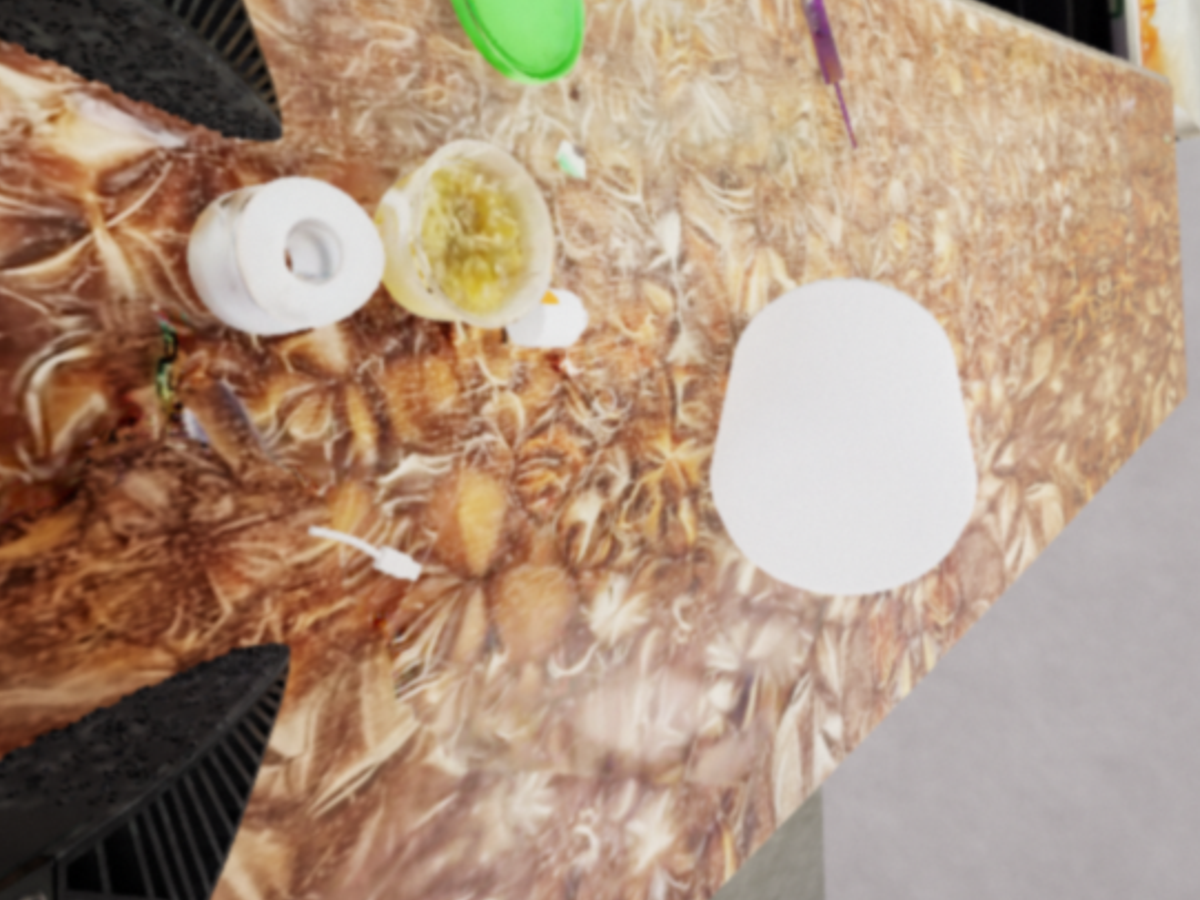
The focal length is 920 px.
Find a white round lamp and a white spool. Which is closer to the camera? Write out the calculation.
White round lamp: at (846, 413), depth ≈ 40.6 cm
White spool: at (313, 298), depth ≈ 30.7 cm
Comparison: 30.7 < 40.6
Closer to the camera: white spool
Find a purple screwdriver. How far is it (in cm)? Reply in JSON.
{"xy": [821, 23], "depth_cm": 61.6}
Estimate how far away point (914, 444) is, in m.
0.406
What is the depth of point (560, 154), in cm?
43.6
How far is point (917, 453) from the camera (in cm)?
40.7
